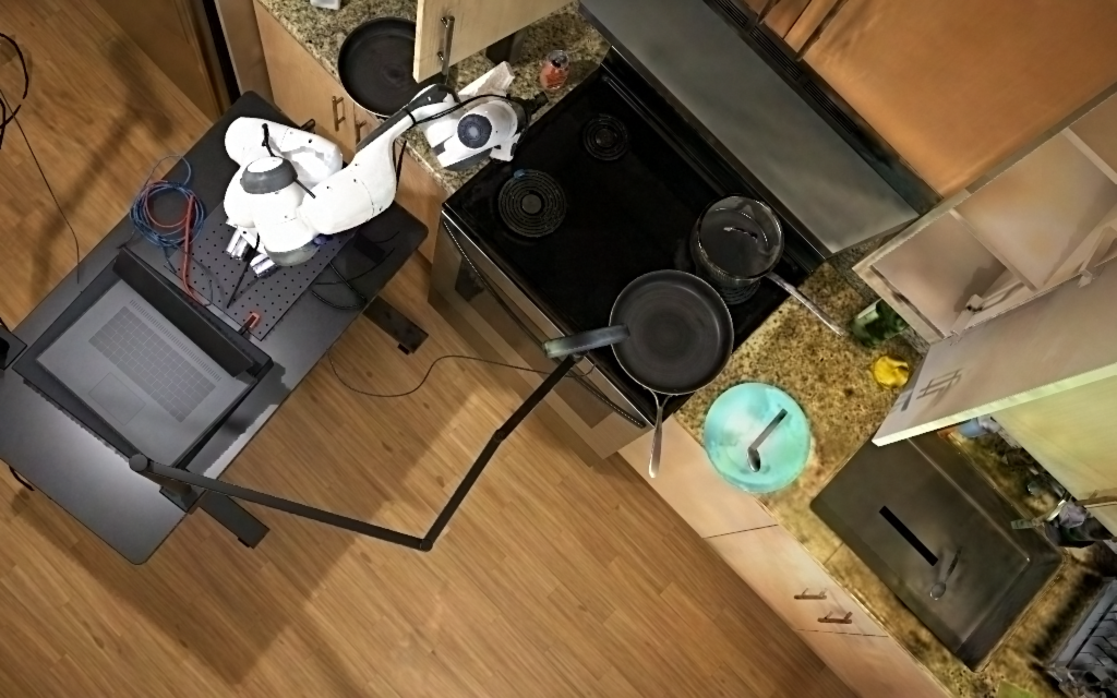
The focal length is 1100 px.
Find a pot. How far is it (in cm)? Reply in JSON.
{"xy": [694, 245], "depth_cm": 271.4}
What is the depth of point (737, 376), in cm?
277.7
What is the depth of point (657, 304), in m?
2.71
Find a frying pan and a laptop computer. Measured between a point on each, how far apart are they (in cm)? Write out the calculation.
Frying pan: pixel (692, 336), depth ≈ 271.0 cm
Laptop computer: pixel (147, 392), depth ≈ 253.7 cm
Difference across the image ≈ 128.4 cm
Depth difference = 271.0 − 253.7 = 17.3 cm
Total distance = √(difference across the image² + depth difference²) = √(128.4² + 17.3²) = 129.6 cm
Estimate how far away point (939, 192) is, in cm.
185.9
